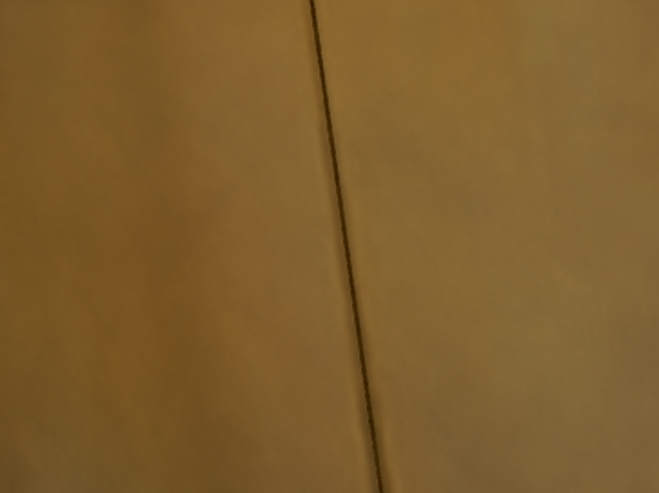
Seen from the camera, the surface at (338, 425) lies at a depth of 40.4 in.
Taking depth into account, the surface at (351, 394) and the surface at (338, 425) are 1.0 in apart.
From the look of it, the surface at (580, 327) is 39.2 in from the camera.
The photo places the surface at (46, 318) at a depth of 41.3 in.
